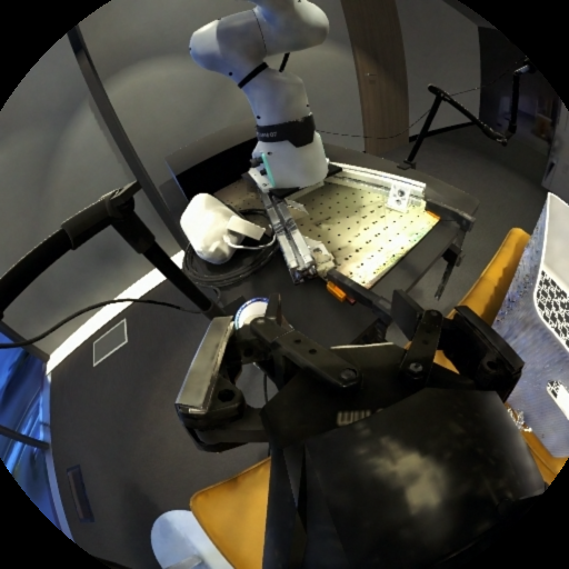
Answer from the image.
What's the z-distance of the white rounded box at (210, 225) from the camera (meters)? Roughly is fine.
roughly 0.34 m

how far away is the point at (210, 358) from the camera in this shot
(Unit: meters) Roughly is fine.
roughly 0.08 m

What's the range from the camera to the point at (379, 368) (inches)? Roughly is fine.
roughly 3 in

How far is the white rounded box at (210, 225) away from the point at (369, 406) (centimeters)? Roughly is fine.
roughly 34 cm

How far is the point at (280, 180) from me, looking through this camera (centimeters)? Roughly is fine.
roughly 44 cm

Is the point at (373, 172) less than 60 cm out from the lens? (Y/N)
Y

